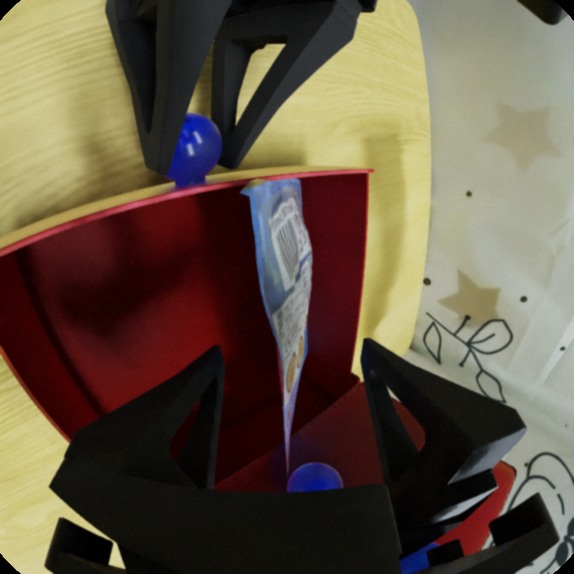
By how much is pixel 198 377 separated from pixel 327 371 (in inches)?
6.67

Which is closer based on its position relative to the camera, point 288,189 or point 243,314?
point 288,189

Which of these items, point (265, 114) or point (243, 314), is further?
point (243, 314)

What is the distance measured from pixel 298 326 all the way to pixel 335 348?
0.319 feet

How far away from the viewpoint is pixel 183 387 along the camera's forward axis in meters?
0.073

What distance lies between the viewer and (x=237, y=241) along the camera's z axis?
170 millimetres

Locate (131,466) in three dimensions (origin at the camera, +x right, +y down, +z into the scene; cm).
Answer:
(-3.3, 3.8, 4.1)

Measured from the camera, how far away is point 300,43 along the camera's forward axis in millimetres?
66

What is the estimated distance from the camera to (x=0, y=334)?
0.171 ft

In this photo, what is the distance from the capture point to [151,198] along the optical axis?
0.224 ft

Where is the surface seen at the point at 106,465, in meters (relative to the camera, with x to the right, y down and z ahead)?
(-0.037, 0.036, 0.038)

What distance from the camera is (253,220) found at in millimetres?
74

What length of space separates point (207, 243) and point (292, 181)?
6.3 centimetres

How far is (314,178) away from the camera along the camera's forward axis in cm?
17.0

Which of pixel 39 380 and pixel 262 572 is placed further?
pixel 39 380

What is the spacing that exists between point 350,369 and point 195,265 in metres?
0.143

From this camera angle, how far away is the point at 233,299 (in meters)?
0.183
